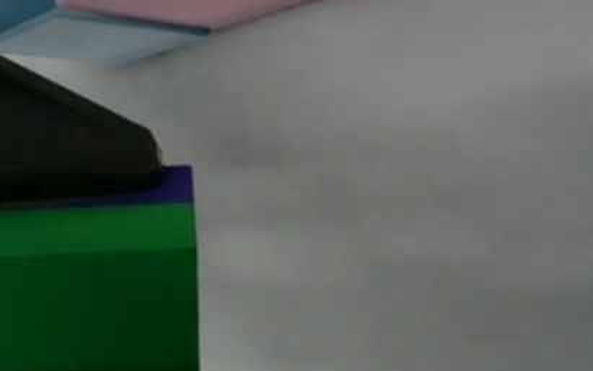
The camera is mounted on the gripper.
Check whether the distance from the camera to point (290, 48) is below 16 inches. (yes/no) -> yes
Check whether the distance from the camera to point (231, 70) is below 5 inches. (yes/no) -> no
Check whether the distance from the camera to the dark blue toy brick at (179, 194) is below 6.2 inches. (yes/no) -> yes
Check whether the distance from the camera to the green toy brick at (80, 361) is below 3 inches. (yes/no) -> no
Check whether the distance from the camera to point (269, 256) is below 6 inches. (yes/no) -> no
